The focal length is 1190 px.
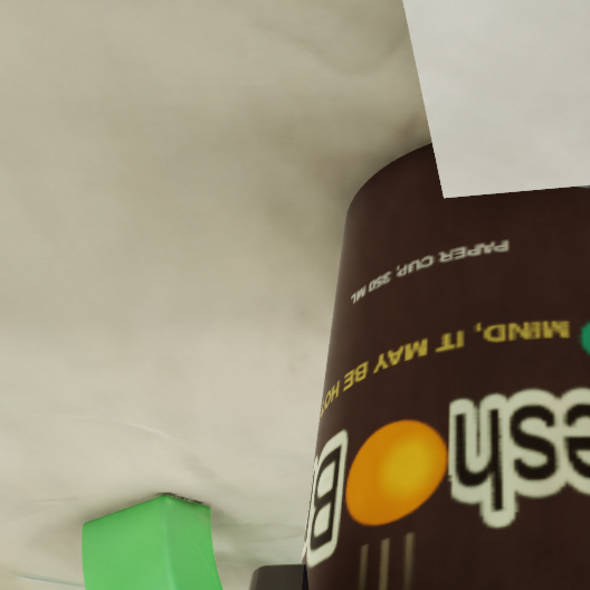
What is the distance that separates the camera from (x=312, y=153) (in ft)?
0.65

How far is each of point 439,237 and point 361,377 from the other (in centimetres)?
2.4

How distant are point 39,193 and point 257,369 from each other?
0.08m

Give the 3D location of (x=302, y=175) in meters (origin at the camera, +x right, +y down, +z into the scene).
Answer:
(0.001, -0.020, 0.203)

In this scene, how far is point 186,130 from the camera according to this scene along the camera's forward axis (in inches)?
7.60

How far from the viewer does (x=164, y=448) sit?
31.7 cm

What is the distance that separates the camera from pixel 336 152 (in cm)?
19.7

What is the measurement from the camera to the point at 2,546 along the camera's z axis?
397mm

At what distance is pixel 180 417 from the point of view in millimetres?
297

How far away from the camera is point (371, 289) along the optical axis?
0.613ft

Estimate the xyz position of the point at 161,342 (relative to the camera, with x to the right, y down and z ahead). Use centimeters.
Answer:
(-2.9, 1.0, 26.0)

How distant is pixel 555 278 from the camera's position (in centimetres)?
17.1

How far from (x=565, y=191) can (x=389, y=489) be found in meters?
0.05

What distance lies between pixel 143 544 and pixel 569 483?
21.6 cm

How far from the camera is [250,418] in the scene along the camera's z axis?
0.977 feet

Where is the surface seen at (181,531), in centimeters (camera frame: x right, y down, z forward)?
(-3.3, 6.9, 34.6)
